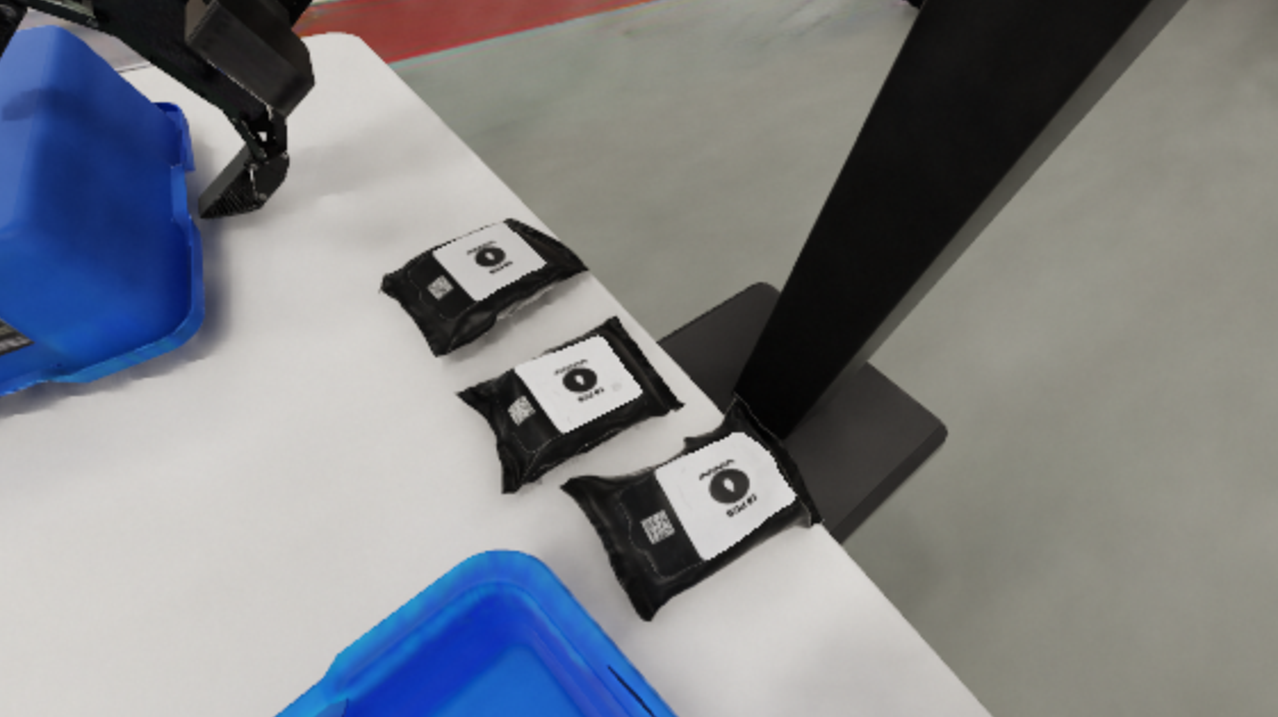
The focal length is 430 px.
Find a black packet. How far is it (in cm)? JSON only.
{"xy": [657, 547], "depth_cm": 22.7}
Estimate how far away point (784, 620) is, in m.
0.238
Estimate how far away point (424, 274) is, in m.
0.306
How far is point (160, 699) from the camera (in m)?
0.207
